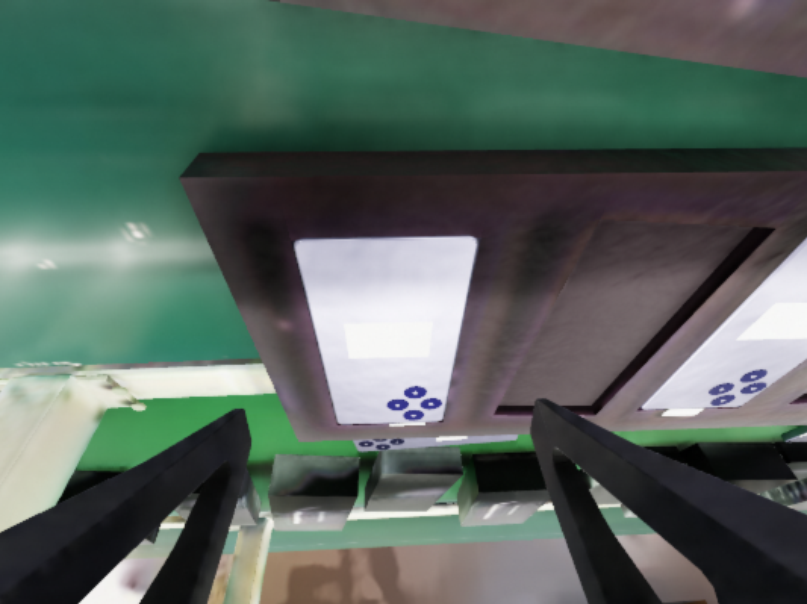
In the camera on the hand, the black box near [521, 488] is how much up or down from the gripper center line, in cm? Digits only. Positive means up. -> -25.8
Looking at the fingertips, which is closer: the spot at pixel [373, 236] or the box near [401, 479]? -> spot at pixel [373, 236]
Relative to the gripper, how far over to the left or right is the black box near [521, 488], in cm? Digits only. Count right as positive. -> 14.0
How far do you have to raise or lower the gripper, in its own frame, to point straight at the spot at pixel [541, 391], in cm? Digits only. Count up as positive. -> -7.9
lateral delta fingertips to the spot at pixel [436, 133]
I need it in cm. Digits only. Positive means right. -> 1.9
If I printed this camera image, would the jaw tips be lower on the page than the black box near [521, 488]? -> no
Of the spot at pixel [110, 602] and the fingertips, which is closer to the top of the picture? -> the fingertips
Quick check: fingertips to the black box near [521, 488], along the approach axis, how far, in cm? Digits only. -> 17.7
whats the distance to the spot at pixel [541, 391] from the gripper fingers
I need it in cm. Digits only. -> 17.2
